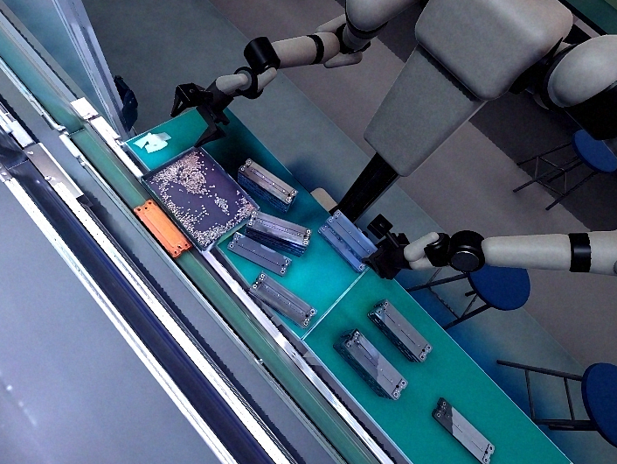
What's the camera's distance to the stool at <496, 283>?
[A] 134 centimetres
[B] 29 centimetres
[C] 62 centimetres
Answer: A
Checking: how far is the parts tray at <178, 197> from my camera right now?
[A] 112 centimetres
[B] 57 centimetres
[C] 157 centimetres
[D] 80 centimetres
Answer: D
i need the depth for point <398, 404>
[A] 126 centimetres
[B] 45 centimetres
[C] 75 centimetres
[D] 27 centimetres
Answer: C
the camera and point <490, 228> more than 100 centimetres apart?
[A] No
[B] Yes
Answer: B
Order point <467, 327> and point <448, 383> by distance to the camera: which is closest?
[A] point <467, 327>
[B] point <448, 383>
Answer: B
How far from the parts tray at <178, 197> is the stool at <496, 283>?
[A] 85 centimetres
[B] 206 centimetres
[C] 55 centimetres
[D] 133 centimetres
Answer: D
